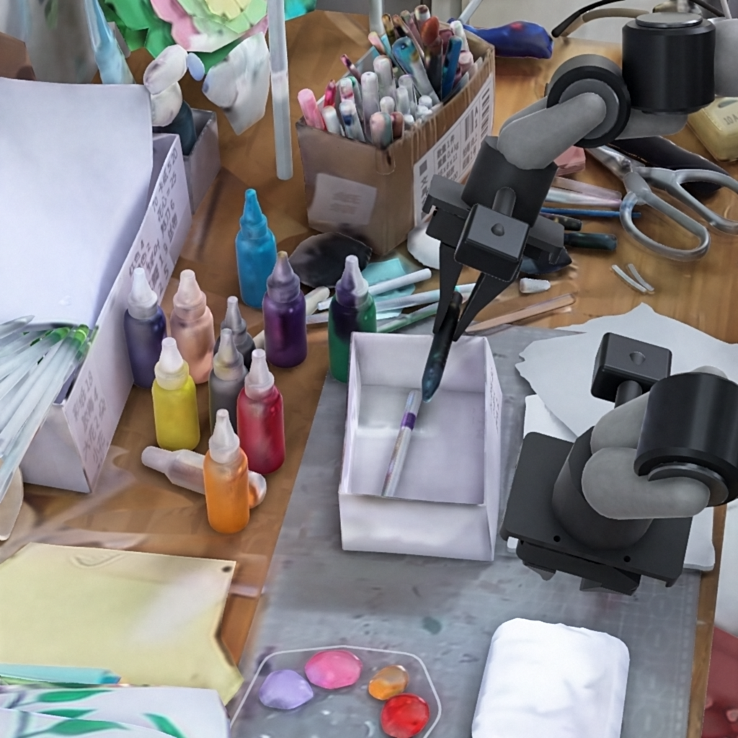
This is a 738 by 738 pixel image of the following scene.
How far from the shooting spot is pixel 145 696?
139.5cm

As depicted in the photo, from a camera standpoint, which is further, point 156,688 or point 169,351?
point 169,351

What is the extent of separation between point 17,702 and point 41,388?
216 millimetres

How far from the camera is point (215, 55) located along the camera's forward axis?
5.961 ft

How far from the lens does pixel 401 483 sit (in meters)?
1.557

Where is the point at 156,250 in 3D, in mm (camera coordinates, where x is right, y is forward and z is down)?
(-166, 1685, -93)

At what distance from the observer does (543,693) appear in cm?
138.5

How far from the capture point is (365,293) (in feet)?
5.227

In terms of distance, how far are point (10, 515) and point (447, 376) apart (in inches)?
13.40

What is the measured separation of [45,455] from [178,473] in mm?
96

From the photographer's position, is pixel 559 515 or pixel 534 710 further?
pixel 534 710

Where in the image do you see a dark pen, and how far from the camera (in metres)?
(452, 313), 1.567 metres

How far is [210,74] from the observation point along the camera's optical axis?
1.723 metres

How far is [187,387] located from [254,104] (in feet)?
1.158

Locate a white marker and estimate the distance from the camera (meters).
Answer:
(405, 435), 1.578 meters

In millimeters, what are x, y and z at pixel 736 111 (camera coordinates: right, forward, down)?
(315, 1841, -221)

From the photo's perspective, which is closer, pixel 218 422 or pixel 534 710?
pixel 534 710

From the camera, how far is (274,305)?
1619mm

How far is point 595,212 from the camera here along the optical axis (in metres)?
1.784
